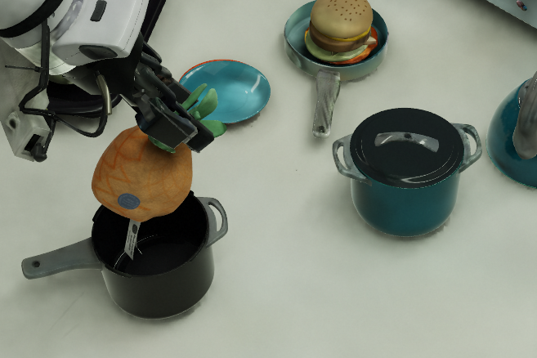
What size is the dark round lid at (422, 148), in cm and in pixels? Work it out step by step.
True span: about 11.3 cm
Edges: (350, 148), (463, 148)
Span in the image = 463 - 350 = 113 px
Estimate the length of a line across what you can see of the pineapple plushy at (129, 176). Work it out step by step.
True span: about 8.6 cm
Edges: (103, 153), (171, 212)
Span in the image = sqrt((171 - 103)^2 + (212 - 153)^2) = 90 px
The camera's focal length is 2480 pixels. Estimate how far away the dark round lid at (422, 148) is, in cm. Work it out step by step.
Depth = focal length * true span / span in the image = 2480 * 11.3 / 113 = 248.0 cm
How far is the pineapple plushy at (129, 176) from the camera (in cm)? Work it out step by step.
Depth = focal length * true span / span in the image = 2480 * 8.6 / 90 = 237.0 cm
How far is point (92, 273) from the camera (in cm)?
246.6
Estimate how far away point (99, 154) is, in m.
2.58
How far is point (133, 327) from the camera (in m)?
2.42
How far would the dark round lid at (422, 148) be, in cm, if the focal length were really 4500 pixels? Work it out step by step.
Depth = focal length * true span / span in the image = 4500 * 11.3 / 113 = 450.0 cm
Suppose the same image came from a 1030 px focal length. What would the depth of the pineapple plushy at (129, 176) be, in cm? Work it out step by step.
Depth = focal length * true span / span in the image = 1030 * 8.6 / 90 = 98.4 cm
